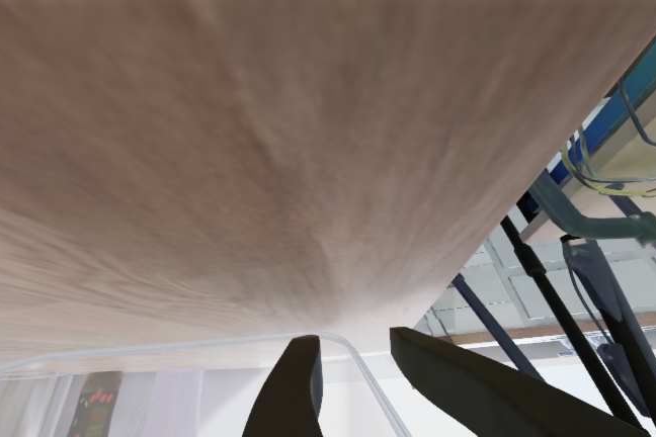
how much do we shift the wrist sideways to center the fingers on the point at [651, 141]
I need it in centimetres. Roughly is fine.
Probably 31 centimetres to the right.

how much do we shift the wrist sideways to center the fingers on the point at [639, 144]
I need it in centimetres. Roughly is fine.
Probably 31 centimetres to the right.

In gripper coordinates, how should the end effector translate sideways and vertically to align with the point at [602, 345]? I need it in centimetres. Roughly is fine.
Shift 39 centimetres to the right and 9 centimetres down.

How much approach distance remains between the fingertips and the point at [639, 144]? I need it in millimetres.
The point at [639, 144] is 87 millimetres ahead.

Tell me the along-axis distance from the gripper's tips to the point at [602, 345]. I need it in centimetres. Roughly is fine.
19 centimetres or so.

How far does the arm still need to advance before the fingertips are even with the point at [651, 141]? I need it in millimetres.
76 millimetres along the approach axis.

